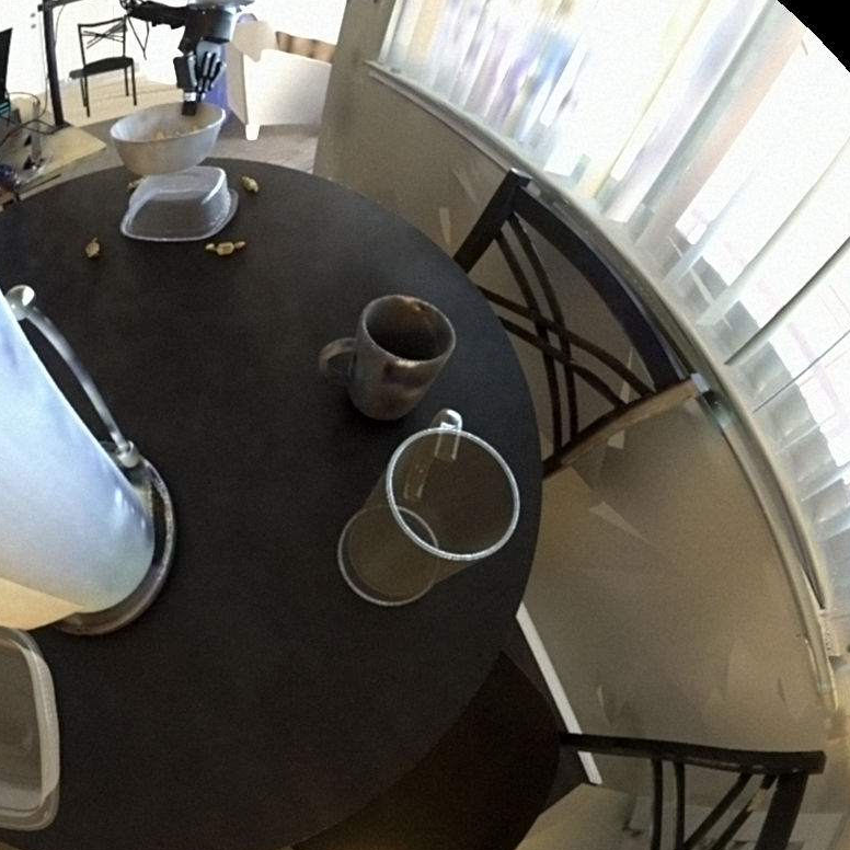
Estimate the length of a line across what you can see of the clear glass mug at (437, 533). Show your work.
Real span ≈ 7.4 cm
Endpoints: (381, 475), (469, 566)
Span in the image = √((469 - 381)² + (566 - 475)²) = 127 px
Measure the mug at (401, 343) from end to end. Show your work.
Real span ≈ 12.1 cm
Endpoints: (350, 396), (436, 309)
Span in the image = √((436 - 350)² + (396 - 309)²) = 122 px
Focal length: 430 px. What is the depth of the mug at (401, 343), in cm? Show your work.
Depth = focal length × real span / span in the image = 430 × 12.1 / 122 = 42.6 cm
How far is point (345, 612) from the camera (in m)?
0.351
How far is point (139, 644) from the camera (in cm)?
29.4
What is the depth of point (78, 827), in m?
0.203
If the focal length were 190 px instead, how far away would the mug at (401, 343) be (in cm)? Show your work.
Depth = focal length × real span / span in the image = 190 × 12.1 / 122 = 18.8 cm
